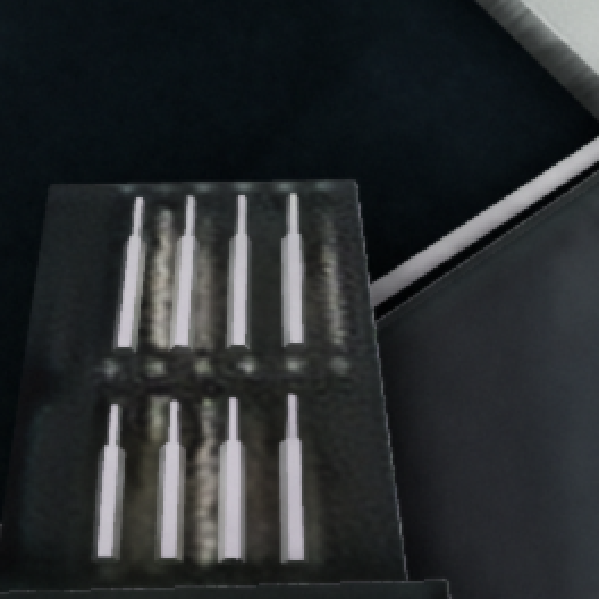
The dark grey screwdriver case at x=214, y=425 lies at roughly five inches from the camera.
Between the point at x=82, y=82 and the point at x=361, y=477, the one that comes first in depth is the point at x=361, y=477.
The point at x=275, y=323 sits five inches from the camera.
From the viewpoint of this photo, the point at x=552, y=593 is five inches away.
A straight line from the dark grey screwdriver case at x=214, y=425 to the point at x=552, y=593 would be two inches long.
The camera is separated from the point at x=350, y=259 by five inches.
